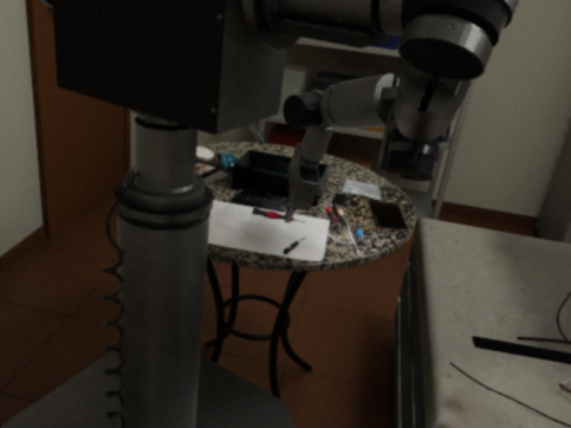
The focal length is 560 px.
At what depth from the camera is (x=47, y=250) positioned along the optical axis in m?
2.503

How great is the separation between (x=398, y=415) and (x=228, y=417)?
57.0 centimetres

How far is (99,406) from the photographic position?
124.2cm

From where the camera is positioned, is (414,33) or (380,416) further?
(380,416)

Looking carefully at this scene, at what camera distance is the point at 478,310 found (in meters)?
1.523

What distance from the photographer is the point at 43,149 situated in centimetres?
240.4

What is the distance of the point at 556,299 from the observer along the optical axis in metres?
1.626

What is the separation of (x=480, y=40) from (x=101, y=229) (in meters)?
2.453

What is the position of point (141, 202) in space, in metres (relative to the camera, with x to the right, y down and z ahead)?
(-0.231, -0.018, 0.874)

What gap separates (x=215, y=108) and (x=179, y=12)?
12.8 cm

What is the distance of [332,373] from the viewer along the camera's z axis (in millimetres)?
2010

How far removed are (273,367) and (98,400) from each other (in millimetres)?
565

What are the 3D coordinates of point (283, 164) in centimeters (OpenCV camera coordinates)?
(-0.8, -13.8, 157.8)

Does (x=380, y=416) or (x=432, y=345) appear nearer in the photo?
(x=432, y=345)

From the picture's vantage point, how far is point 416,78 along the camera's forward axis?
2.217 ft

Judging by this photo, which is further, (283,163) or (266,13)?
(283,163)

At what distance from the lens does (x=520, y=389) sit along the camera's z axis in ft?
4.115
